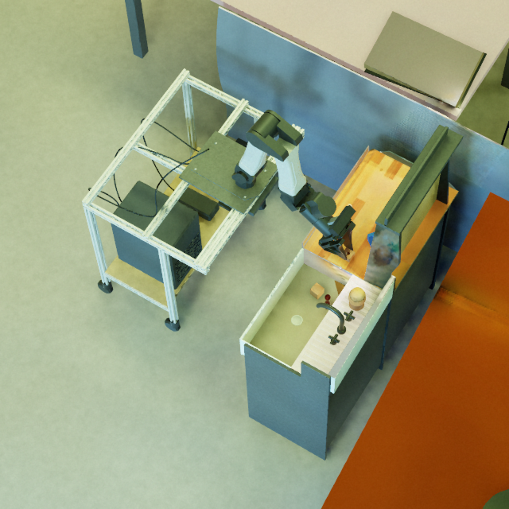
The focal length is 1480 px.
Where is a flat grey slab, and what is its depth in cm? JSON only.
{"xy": [424, 71], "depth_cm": 431.9}
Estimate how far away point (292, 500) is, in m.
4.47
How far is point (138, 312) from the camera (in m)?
4.77
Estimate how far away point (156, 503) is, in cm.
447.5
